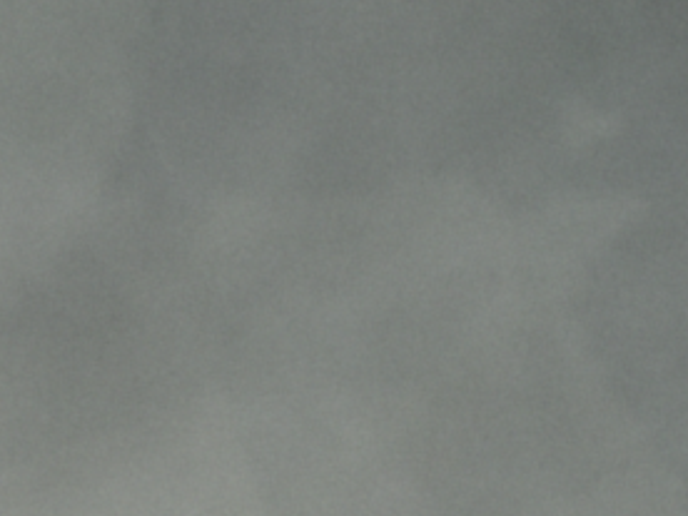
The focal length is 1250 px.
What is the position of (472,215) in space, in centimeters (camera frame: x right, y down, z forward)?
(1.6, -0.5, 15.6)

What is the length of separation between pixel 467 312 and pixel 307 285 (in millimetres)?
20

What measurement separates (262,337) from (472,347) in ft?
0.09

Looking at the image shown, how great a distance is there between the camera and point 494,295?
157 millimetres

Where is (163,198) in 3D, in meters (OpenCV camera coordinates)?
(-0.022, -0.007, 0.151)

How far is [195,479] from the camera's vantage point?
154 mm

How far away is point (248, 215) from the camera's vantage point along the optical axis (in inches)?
6.01

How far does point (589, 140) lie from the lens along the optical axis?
0.16m

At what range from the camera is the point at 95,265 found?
15.1cm

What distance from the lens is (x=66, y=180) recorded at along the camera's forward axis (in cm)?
14.9

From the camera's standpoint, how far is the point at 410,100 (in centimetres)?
15.4

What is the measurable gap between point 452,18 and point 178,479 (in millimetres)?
66

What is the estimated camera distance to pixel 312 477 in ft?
0.51

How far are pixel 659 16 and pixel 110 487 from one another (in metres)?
0.09

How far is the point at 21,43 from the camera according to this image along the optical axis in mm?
147

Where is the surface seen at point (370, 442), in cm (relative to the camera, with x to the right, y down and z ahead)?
(0.3, 2.2, 15.7)
